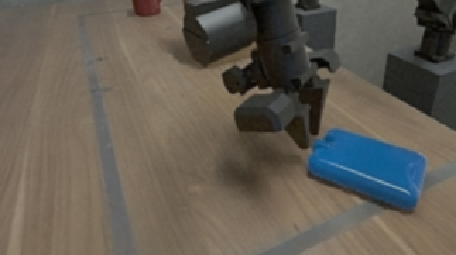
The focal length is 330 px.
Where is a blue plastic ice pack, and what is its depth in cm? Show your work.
Pixel: (391, 181)
Edges: (313, 147), (422, 184)
Size in the image = √((422 - 313)² + (184 - 147)²) = 115 px
True size ≈ 13.4 cm
Depth = focal length × true size / size in the image = 330 × 13.4 / 115 = 38.5 cm
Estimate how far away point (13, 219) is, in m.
0.365
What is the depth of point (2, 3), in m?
1.156
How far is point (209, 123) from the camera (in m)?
0.526
